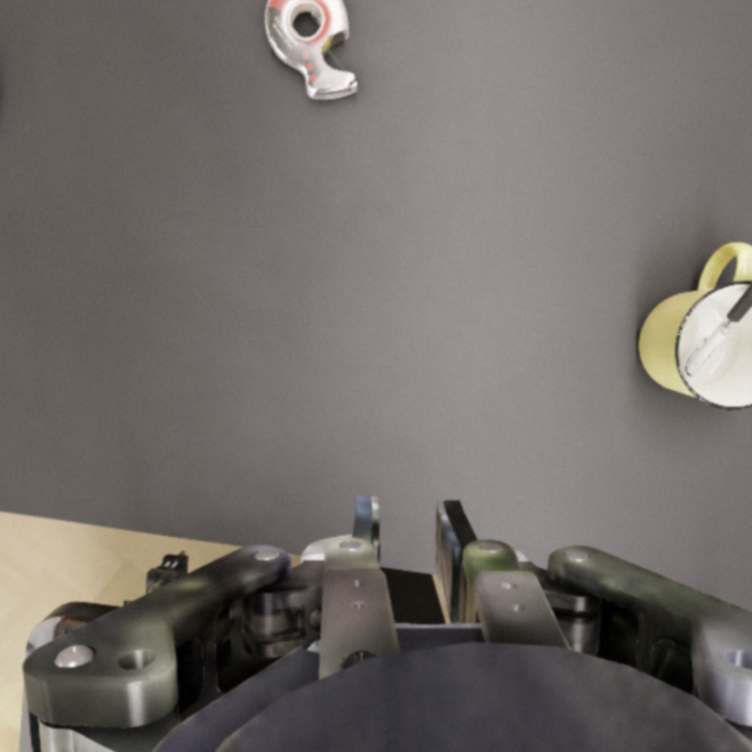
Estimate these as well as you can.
**By how much, and which way, is the pen at column 709, row 347 off to the side of the gripper? Spell it out.**
ten inches right

**How far must the jaws travel forward to reach the level of the pen at column 709, row 347? Spell it out.**
thirteen inches

**side-to-side offset of the spot at column 481, row 518 from fingertips
Spell it out.**
four inches right

**How far forward is the spot at column 155, row 275, measured from the fingertips along where the gripper points? Spell it out.**
fifteen inches

**How far must the arm move sideways so the gripper is aligned with the spot at column 155, row 275? Spell it out.**
eight inches left

**How far in front of the end effector tip, along its axis, is the spot at column 197, row 495? Spell it out.**
fifteen inches

